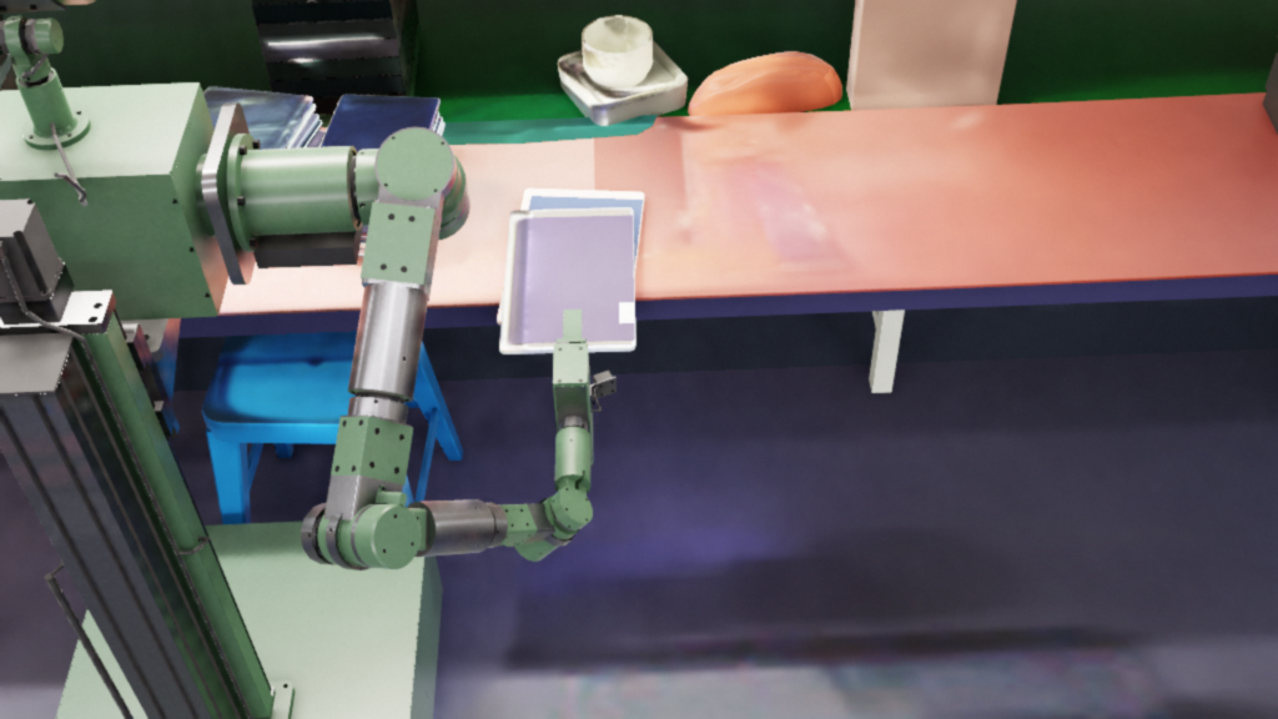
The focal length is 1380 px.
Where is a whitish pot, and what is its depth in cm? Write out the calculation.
Pixel: (635, 68)
Opposite edges: (584, 27), (648, 114)
Span in pixels = √((648 − 584)² + (114 − 27)²) = 108 px
Actual span ≈ 17.8 cm
Distance = focal length × actual span / span in pixels = 1380 × 17.8 / 108 = 227.4 cm
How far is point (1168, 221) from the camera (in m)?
2.034
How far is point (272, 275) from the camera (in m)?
1.996
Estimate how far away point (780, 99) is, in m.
2.243
